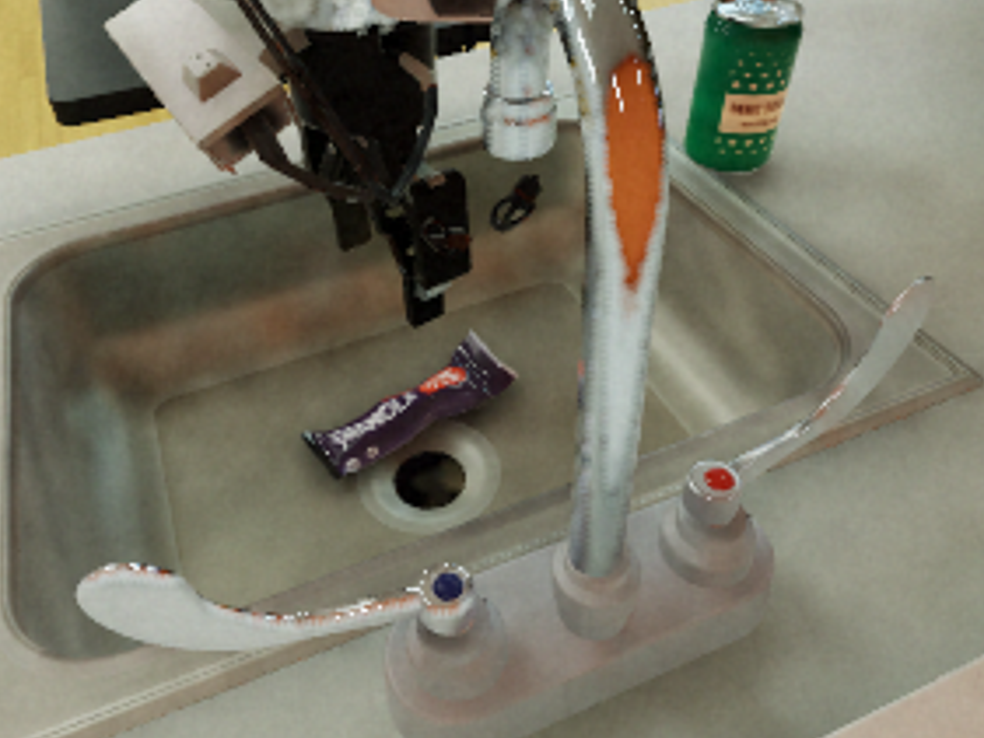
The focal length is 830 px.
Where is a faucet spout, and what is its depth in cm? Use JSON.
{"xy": [614, 271], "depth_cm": 18.5}
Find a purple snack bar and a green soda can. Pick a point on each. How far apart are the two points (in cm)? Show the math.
Purple snack bar: at (344, 449), depth: about 51.5 cm
Green soda can: at (737, 29), depth: about 48.6 cm
Offset in the image plane: about 34.4 cm
Depth offset = 51.5 - 48.6 = 2.9 cm
Straight-line distance = sqrt(offset in the image plane^2 + depth offset^2) = sqrt(34.4^2 + 2.9^2) = 34.5 cm
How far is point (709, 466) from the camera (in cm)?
29.0
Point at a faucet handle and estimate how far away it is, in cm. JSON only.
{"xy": [148, 603], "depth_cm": 23.2}
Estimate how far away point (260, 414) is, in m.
0.563
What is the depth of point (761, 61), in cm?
48.9
